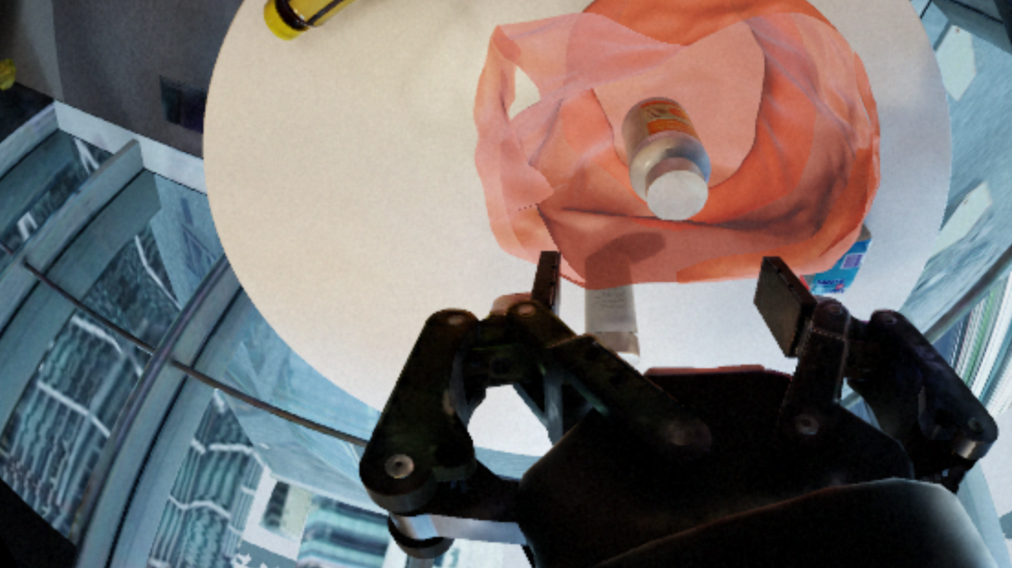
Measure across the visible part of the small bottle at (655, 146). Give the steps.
True size ≈ 5.0 cm
Endpoints: (627, 155), (698, 135)
Size in pixels = √((698 − 627)² + (155 − 135)²) = 74 px
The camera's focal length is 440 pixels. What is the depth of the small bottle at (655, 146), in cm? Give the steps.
Distance from the camera = focal length × true size / size in pixels = 440 × 5.0 / 74 = 29.7 cm
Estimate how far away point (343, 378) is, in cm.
61.8
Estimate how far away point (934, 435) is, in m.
0.070
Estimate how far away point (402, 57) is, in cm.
30.2
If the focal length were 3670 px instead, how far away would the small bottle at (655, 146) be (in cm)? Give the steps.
Distance from the camera = focal length × true size / size in pixels = 3670 × 5.0 / 74 = 248.0 cm
